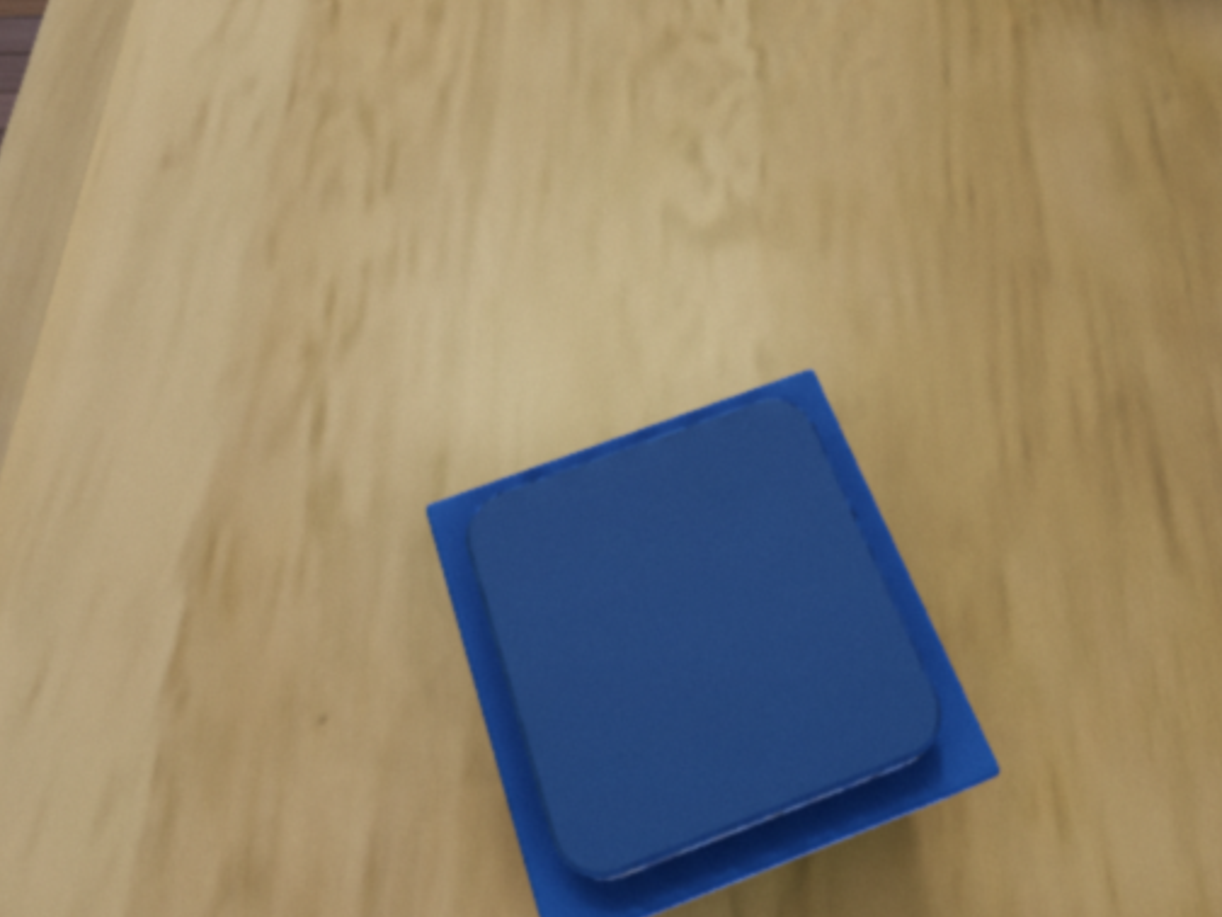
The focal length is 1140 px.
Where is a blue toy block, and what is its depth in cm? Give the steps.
Position in the image: (721, 581)
Endpoints: (607, 441), (777, 865)
Size in the image = sqrt((777 - 607)**2 + (865 - 441)**2) = 457 px
Actual size ~ 3.1 cm
Depth = focal length * actual size / size in the image = 1140 * 3.1 / 457 = 7.7 cm
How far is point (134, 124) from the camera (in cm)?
15.4
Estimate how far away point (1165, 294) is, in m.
0.13
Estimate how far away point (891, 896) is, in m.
0.11
